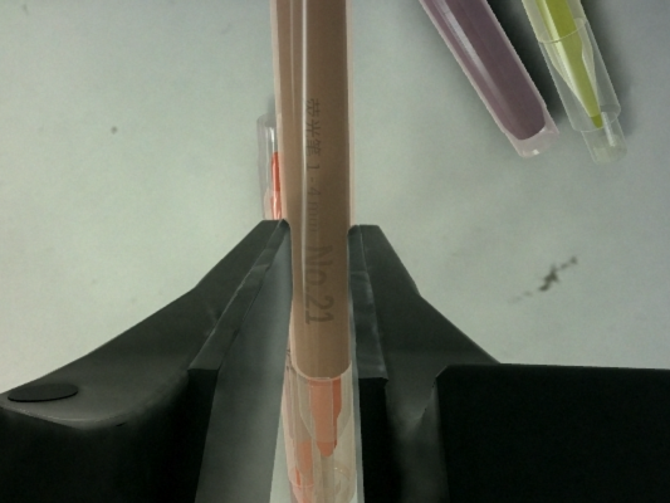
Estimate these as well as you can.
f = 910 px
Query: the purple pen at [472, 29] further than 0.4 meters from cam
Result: No
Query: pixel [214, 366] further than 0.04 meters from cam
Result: Yes
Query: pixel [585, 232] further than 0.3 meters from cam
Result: No
